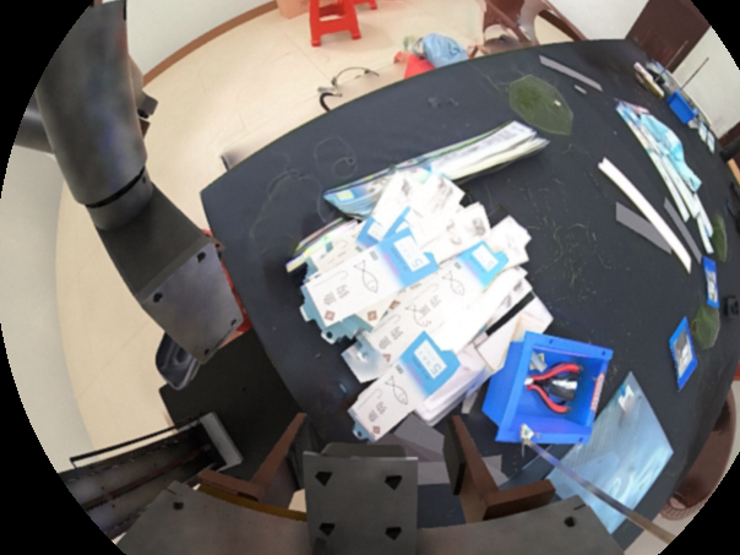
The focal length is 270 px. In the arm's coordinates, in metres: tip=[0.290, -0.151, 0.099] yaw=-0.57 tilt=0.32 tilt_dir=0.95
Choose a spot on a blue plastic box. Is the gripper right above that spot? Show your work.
Blue plastic box: at (543, 426)
Going straight down, the gripper lands at: (382, 387)
Gap right in the picture ≈ 0.194 m
Gap up in the picture ≈ -0.071 m
Picture right, in the arm's axes = (cos(yaw), sin(yaw)) = (cos(-0.57), sin(-0.57)) = (0.842, -0.540)
Picture up, in the arm's axes = (-sin(yaw), cos(yaw)) = (0.540, 0.842)
Move = gap right × picture right + gap up × picture up = 0.194 × (0.842, -0.540) + (-0.071) × (0.540, 0.842) = (0.125, -0.165) m
Goal = tip + move = (0.290, -0.151) + (0.125, -0.165) = (0.415, -0.316) m
Length of the move = √(0.125² + (-0.165)²) = 0.207 m
Lined up (within 0.02 m)? 0.207 ≥ 0.02, so no
